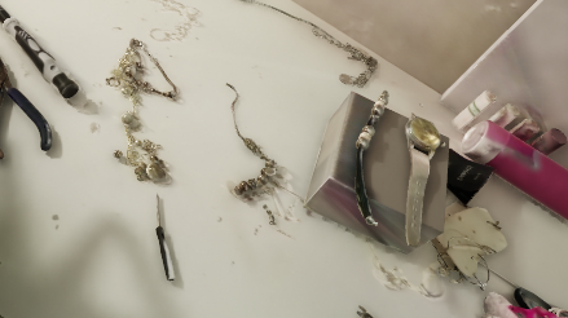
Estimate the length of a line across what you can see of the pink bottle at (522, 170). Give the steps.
Physical size ≈ 4.8 cm
Endpoints: (513, 185), (536, 150)
Size in the image = √((536 - 513)² + (185 - 150)²) = 42 px
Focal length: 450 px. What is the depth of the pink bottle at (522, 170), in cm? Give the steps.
Distance = focal length · physical size / size in the image = 450 · 4.8 / 42 = 51.4 cm
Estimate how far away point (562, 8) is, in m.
0.462
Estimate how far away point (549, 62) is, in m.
0.504
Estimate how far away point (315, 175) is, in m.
0.457
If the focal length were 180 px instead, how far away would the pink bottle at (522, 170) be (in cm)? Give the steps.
Distance = focal length · physical size / size in the image = 180 · 4.8 / 42 = 20.6 cm
